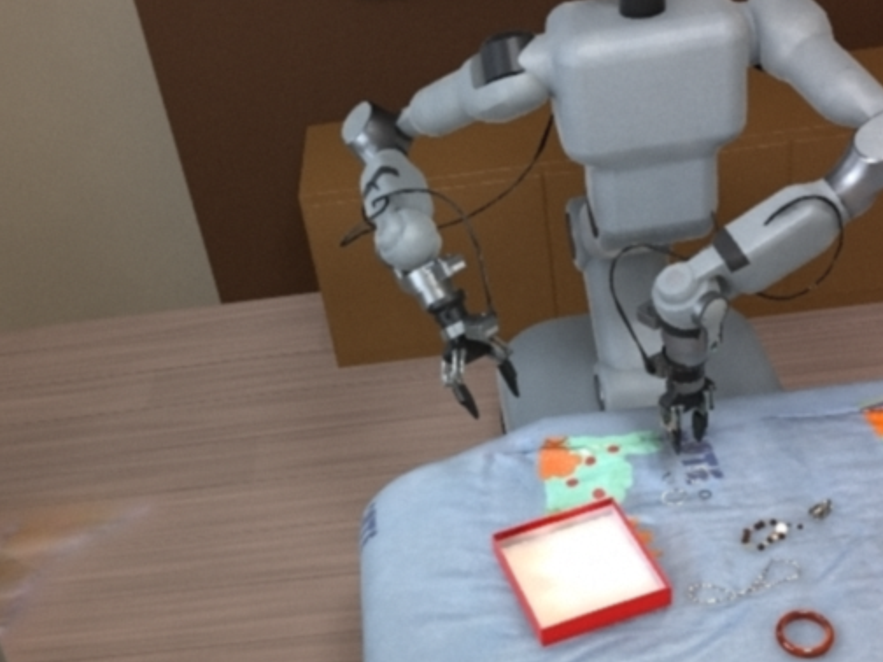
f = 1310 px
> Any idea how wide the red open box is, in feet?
0.7 ft
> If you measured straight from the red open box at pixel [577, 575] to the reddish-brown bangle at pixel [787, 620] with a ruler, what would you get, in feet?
1.0 ft
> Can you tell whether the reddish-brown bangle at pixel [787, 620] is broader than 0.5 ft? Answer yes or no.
no
